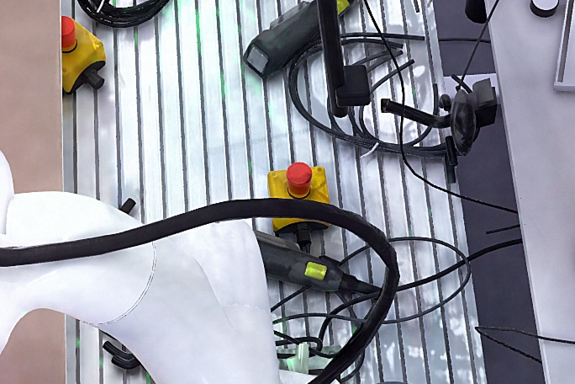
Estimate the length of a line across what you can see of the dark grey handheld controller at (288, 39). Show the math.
Physical span ≈ 5.8 cm
Endpoints: (272, 22), (299, 51)
Span in the image = √((299 − 272)² + (51 − 22)²) = 40 px
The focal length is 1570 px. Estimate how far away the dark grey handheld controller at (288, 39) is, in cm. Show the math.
Depth = focal length × physical span ÷ span in the image = 1570 × 5.8 ÷ 40 = 227.7 cm
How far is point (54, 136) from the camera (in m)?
2.028
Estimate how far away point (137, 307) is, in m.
1.476
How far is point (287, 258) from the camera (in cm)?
206.0
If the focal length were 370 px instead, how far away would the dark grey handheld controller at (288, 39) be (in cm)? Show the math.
Depth = focal length × physical span ÷ span in the image = 370 × 5.8 ÷ 40 = 53.6 cm
